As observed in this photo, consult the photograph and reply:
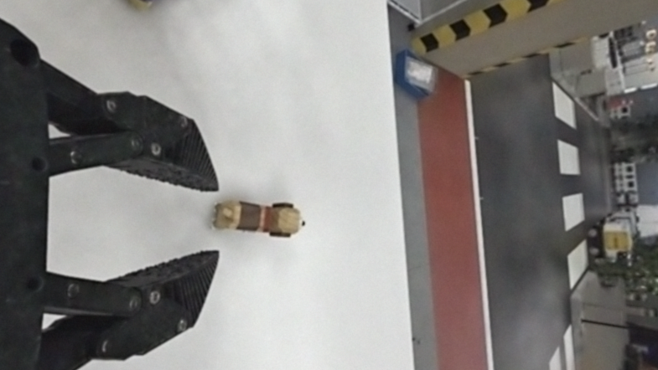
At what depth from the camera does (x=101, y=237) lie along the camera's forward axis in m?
0.20

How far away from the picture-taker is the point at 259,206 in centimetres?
24.3

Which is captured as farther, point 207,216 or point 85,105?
point 207,216

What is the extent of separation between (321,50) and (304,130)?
0.09 metres

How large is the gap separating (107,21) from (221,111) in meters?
0.09

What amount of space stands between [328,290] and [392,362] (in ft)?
0.49

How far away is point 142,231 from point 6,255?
0.542ft

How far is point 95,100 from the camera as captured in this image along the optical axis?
0.10 metres

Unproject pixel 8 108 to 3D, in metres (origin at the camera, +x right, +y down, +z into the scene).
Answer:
(-0.062, -0.015, 0.064)

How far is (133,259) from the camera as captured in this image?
209 mm

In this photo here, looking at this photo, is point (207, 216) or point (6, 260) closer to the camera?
point (6, 260)

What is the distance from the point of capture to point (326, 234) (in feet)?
1.09

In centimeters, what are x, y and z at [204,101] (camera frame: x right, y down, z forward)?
(-9.5, -6.3, 25.4)

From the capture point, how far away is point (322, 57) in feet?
1.16

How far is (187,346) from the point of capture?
0.23 metres

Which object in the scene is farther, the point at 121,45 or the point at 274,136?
the point at 274,136

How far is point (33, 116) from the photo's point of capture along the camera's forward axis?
0.07 m

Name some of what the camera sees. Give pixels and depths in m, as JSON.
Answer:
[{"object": "puppy", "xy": [275, 217], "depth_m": 0.242}, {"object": "container", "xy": [406, 75], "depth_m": 2.006}]
